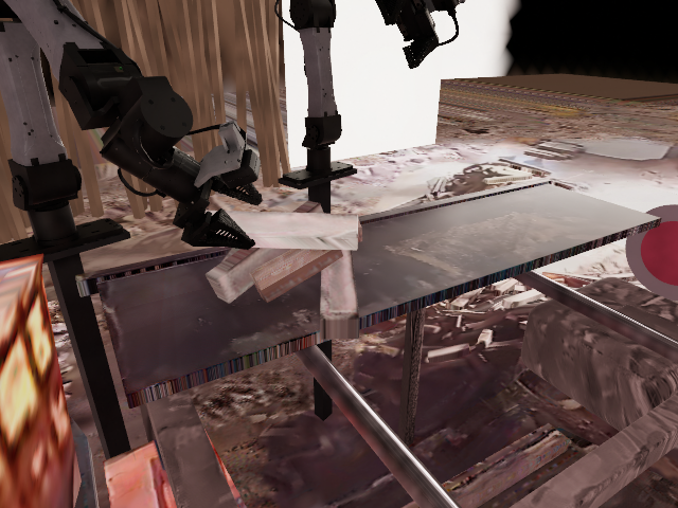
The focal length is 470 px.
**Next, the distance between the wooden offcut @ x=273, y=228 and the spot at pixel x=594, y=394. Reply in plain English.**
The segment joining the wooden offcut @ x=273, y=228 and the spot at pixel x=594, y=394 has a length of 647 mm.

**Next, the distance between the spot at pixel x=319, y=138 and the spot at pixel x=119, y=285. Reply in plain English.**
The segment joining the spot at pixel x=319, y=138 and the spot at pixel x=119, y=285 has a length of 610 mm.

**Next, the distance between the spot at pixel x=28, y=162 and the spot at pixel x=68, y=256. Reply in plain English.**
The segment joining the spot at pixel x=28, y=162 and the spot at pixel x=68, y=256 has a length of 178 mm.

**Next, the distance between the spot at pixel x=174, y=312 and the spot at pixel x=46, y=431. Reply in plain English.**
The segment joining the spot at pixel x=174, y=312 and the spot at pixel x=46, y=431 has a length of 191 mm.

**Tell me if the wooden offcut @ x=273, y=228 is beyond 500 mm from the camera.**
yes

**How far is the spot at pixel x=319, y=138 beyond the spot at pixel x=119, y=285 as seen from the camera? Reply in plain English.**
From the viewpoint, the spot at pixel x=319, y=138 is farther than the spot at pixel x=119, y=285 by approximately 432 mm.

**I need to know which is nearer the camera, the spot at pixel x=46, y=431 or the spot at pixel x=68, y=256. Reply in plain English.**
Between the spot at pixel x=46, y=431 and the spot at pixel x=68, y=256, the lens is nearest to the spot at pixel x=46, y=431.

